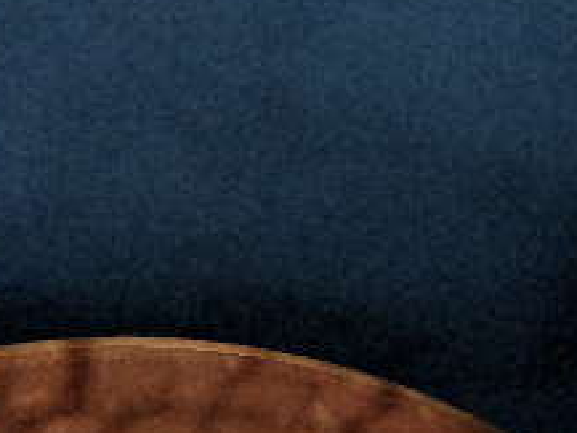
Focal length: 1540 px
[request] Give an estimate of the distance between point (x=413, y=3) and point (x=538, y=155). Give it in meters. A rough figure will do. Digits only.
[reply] 0.02
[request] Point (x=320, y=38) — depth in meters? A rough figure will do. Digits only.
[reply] 0.14
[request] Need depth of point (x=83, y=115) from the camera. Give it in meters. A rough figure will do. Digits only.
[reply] 0.14
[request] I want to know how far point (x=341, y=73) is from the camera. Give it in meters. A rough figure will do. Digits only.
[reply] 0.14
